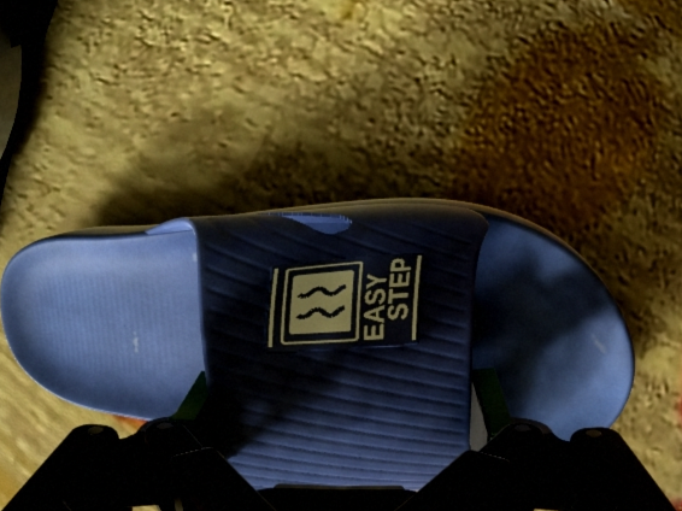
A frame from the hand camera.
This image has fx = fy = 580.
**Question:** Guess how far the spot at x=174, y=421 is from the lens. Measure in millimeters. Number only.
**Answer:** 152

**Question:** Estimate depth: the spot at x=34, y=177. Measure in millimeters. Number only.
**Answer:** 293

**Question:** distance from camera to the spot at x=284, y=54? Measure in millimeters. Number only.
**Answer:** 244

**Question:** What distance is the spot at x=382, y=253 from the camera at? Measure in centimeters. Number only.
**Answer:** 18.0

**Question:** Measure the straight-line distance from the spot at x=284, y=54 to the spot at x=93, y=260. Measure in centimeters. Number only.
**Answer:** 12.4

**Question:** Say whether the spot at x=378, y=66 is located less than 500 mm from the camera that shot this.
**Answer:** yes

